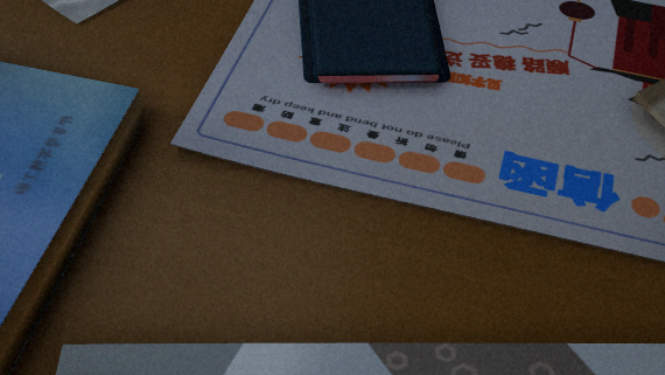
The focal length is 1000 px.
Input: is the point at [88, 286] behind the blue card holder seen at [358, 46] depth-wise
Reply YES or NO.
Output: NO.
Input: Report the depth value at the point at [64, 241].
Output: 357 millimeters.
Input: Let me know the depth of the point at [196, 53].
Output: 446 millimeters.
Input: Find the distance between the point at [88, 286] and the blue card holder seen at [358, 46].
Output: 163 millimeters.
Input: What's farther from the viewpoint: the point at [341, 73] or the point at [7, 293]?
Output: The point at [341, 73].
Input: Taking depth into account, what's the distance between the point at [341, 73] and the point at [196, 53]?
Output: 67 millimeters.
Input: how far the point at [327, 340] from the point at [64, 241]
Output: 100 millimeters.
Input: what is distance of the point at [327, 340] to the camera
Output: 343 millimeters.
